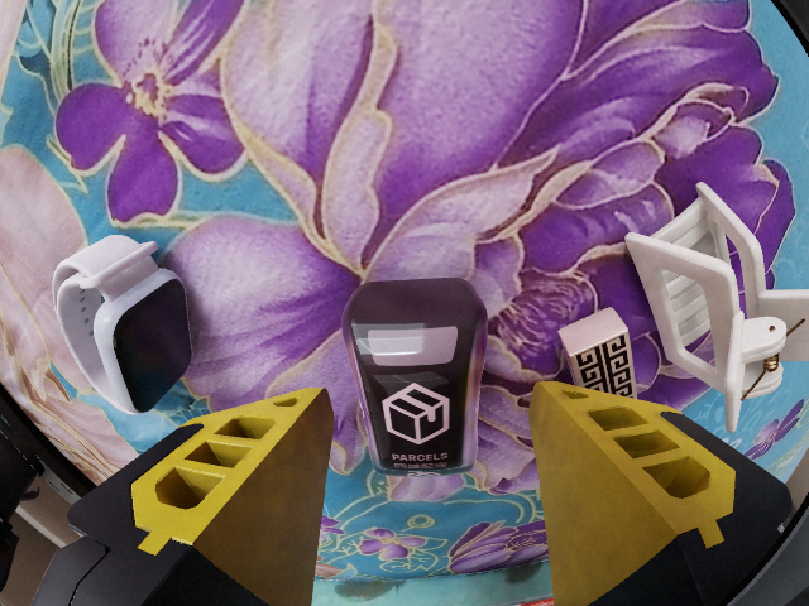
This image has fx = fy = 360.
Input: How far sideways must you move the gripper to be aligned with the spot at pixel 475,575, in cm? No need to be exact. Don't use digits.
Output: four centimetres right
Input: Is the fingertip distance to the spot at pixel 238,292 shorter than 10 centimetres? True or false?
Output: true
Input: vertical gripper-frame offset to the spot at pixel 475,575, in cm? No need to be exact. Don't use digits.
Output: nineteen centimetres down
